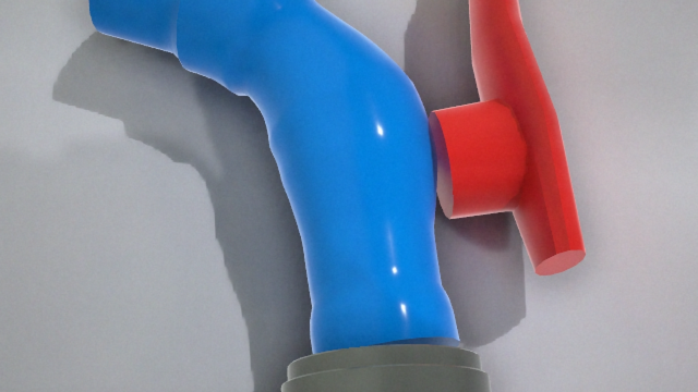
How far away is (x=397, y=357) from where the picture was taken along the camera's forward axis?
108 millimetres

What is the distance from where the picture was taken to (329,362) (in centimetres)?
11.0

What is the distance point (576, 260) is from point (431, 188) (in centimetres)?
2.7

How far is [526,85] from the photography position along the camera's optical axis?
0.127 m

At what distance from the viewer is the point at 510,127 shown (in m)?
0.127

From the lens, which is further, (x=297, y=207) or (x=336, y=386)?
(x=297, y=207)

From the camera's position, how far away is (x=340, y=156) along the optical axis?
0.403ft

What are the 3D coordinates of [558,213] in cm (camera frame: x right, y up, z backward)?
(3.3, -0.3, -12.3)

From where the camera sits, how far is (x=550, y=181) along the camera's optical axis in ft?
0.406

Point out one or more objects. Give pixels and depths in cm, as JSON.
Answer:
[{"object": "blue valve", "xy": [346, 143], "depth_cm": 12.3}]

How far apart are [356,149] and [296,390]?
0.038m

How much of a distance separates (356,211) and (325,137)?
0.013 meters

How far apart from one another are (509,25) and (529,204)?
0.031 metres

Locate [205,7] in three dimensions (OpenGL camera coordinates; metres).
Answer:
(-0.025, 0.033, -0.136)

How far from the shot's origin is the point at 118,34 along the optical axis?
0.148 metres

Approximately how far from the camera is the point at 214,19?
136 millimetres

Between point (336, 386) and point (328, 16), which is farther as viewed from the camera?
point (328, 16)
